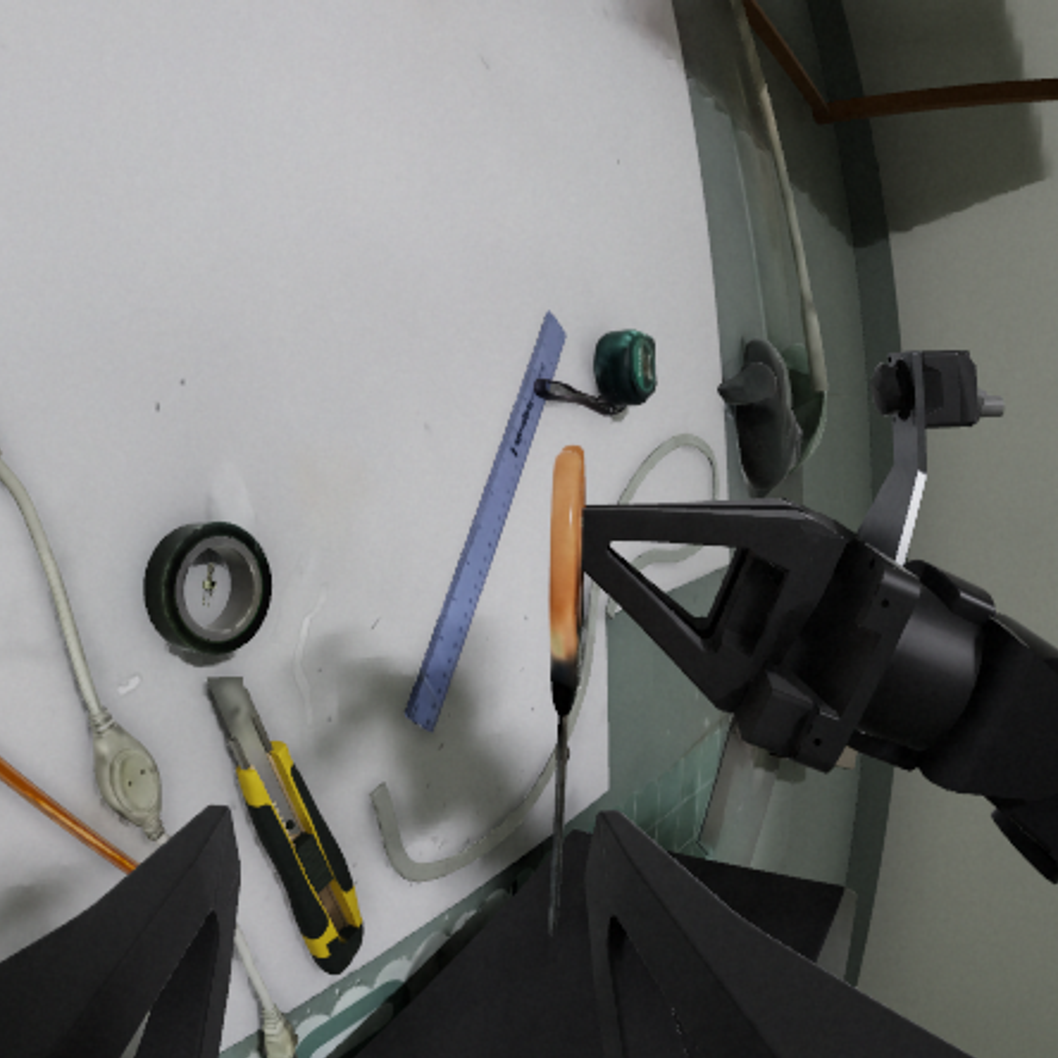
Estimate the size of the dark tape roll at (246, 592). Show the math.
Actual size ≈ 5.6 cm
Opposite edges: (207, 522), (207, 652)
Apparent size = 652 − 522 = 130 px
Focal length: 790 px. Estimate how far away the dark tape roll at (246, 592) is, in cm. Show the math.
Depth = focal length × actual size / apparent size = 790 × 5.6 / 130 = 34.0 cm
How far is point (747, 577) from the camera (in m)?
0.237
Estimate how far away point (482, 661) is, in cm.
51.5
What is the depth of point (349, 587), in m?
0.420
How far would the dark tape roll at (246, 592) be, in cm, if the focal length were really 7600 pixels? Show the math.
Depth = focal length × actual size / apparent size = 7600 × 5.6 / 130 = 327.4 cm
